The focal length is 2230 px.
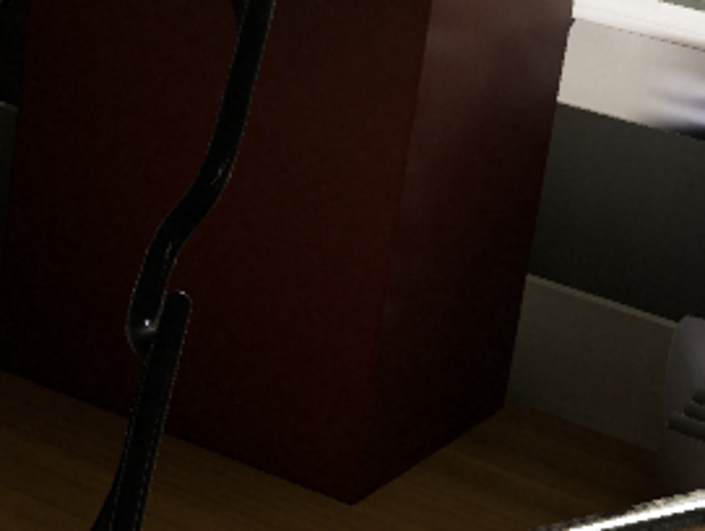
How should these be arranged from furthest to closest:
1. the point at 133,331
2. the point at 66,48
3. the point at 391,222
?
the point at 66,48
the point at 391,222
the point at 133,331

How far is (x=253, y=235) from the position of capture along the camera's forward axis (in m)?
2.357

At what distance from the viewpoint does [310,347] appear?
2.354 metres

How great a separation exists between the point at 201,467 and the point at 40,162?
0.386 metres

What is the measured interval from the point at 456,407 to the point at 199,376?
0.310 metres

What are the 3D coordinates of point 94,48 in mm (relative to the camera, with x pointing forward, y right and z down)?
(2404, -280, -236)

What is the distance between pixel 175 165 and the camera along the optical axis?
2.387m

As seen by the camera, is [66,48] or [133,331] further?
[66,48]

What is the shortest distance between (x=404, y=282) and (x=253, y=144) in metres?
0.214

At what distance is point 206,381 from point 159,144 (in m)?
0.264

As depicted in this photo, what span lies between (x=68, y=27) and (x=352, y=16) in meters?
0.358

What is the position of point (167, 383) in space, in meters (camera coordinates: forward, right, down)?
(0.487, -0.040, 0.026)

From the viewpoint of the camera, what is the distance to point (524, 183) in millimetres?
2536

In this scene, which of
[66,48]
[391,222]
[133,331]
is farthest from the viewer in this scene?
[66,48]

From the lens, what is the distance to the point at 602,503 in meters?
2.475

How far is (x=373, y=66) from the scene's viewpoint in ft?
7.343

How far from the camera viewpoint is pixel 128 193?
2426mm

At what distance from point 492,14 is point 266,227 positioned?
0.327 m

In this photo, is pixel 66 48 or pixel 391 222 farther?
pixel 66 48

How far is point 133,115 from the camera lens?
239.9 cm

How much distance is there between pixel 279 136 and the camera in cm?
231.3

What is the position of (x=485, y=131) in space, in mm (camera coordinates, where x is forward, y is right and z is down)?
(2396, 143, -144)
